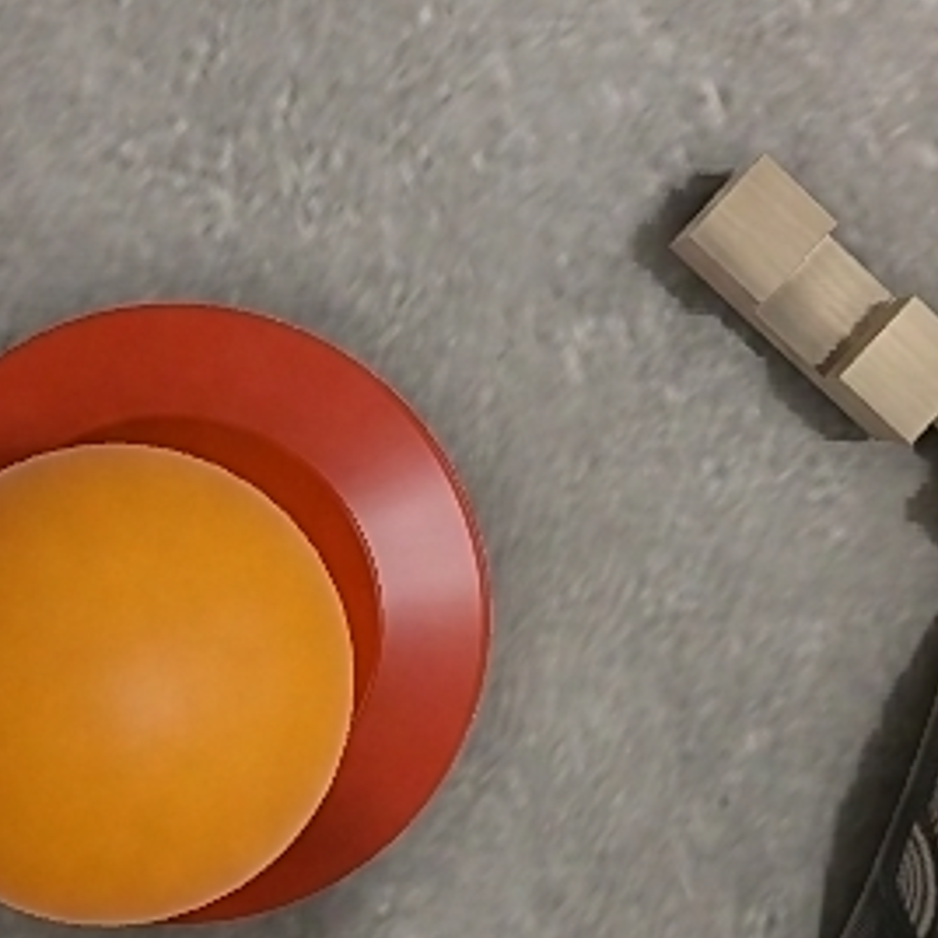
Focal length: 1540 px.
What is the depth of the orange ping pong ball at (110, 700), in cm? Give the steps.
True size ≈ 3.8 cm
Endpoints: (110, 444), (110, 924)
Size in the image = 924 - 444 = 480 px
Depth = focal length × true size / size in the image = 1540 × 3.8 / 480 = 12.2 cm
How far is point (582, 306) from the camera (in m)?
0.176
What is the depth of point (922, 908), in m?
0.166
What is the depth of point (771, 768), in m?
0.180
